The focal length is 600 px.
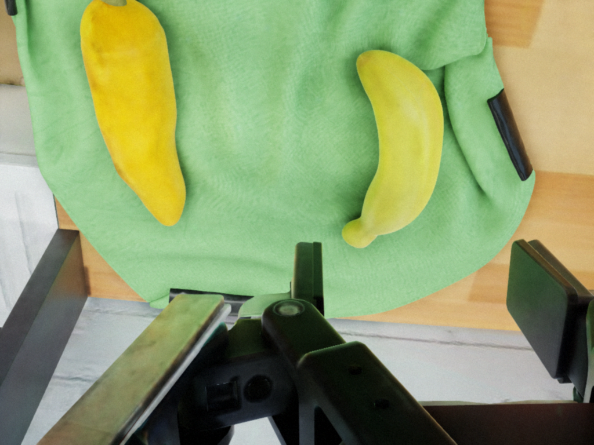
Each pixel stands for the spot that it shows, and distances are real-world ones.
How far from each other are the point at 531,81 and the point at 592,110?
35 mm

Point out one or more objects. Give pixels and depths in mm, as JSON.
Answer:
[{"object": "yellow banana", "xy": [387, 201], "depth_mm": 271}, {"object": "orange yellow vegetable", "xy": [133, 76], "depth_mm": 237}]

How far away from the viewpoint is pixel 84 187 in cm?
30.9

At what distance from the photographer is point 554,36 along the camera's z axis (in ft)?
0.867

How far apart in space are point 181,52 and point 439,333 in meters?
0.216

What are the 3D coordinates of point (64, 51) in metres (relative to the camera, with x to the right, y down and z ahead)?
(-0.103, -0.076, 0.265)

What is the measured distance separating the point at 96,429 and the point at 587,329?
9.4 centimetres

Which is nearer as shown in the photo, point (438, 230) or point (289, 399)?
point (289, 399)

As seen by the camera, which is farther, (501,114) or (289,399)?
(501,114)

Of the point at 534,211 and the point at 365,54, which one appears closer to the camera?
the point at 365,54

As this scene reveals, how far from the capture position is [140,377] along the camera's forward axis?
0.095 metres

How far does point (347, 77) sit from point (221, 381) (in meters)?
0.187

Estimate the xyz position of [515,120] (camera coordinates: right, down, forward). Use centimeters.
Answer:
(10.5, -4.9, 28.7)

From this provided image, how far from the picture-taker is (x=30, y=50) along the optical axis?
26.7cm

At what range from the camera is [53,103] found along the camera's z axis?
0.928 ft

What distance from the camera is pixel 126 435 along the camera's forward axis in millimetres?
87

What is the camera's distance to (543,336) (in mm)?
144

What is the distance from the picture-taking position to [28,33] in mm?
262
